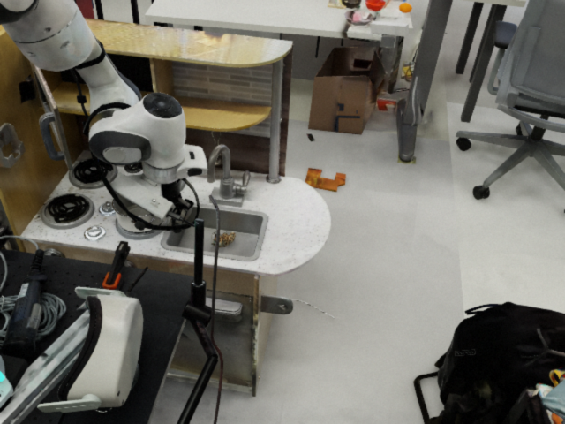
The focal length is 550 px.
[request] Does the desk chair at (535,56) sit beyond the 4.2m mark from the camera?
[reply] No
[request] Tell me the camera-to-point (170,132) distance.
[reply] 1.02m
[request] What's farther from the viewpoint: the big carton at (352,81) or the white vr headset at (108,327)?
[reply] The big carton
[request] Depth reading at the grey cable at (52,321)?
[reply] 1.00m
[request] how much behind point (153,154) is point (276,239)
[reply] 0.38m
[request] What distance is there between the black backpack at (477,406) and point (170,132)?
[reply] 1.03m
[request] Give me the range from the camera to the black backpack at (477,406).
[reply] 1.41m
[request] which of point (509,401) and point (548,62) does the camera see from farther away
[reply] Point (548,62)
